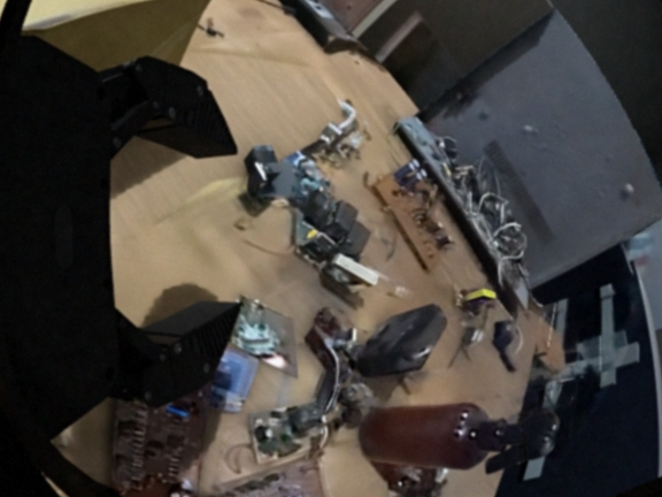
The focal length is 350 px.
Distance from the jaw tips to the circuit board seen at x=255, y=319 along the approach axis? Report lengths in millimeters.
91
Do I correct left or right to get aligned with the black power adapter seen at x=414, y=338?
right
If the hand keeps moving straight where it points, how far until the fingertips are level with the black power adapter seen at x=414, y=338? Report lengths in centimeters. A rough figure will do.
11
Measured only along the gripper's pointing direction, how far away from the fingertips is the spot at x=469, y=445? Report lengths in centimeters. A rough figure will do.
3
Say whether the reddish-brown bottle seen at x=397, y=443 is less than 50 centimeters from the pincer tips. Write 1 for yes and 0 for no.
1
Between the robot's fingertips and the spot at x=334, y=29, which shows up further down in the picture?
the robot's fingertips
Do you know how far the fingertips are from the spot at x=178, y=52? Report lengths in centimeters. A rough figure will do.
17
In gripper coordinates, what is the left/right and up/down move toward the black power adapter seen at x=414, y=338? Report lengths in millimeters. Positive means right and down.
(128, 103)
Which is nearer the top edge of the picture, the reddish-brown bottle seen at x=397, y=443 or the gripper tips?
the gripper tips
